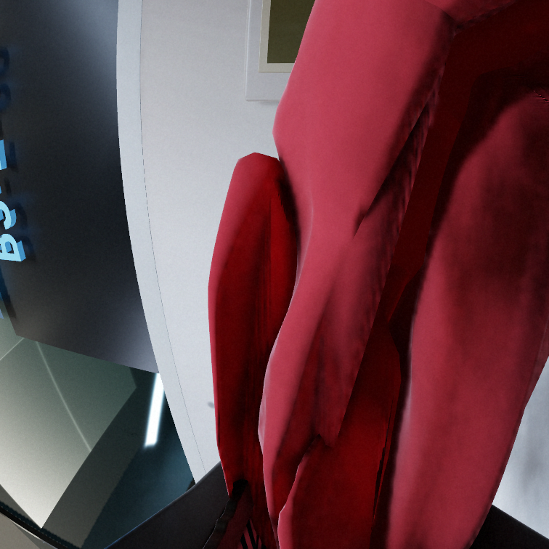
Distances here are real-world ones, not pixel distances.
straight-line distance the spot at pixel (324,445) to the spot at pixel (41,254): 0.561 meters
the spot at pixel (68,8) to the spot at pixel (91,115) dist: 0.138 meters
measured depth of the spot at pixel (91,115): 0.372 meters
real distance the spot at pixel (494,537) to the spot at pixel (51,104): 0.516 meters
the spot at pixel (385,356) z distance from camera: 0.059 meters
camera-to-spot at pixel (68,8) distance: 0.323 meters
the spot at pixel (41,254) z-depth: 0.487 meters
